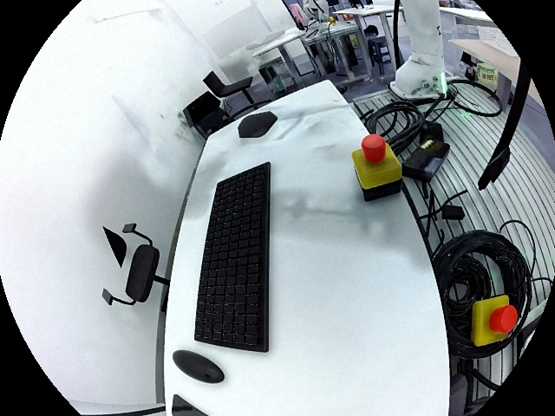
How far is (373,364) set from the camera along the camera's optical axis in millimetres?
194

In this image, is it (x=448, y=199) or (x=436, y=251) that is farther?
(x=448, y=199)

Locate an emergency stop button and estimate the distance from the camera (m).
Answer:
(384, 176), 0.275 m

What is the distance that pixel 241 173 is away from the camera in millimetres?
524

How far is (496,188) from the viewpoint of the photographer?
25.1 centimetres

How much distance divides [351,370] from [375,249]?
19.6 cm

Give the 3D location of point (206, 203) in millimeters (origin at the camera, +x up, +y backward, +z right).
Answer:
(14, -569, -214)

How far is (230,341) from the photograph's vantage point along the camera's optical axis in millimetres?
292

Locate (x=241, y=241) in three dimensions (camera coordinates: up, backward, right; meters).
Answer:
(-0.069, -0.401, -0.075)

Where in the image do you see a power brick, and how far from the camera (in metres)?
(414, 164), 0.359 metres

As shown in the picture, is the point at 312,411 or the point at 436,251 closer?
the point at 312,411

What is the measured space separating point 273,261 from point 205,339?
8.68 inches

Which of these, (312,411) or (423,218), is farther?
(423,218)

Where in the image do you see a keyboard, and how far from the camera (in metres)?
(238,208), 0.456 metres

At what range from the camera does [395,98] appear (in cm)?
54.2

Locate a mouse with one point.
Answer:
(196, 360)

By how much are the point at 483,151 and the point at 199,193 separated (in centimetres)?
87.3

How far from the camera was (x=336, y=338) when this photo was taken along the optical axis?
0.24 meters

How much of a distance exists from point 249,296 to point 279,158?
353mm

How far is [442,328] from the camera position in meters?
0.17

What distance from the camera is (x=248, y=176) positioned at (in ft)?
1.65
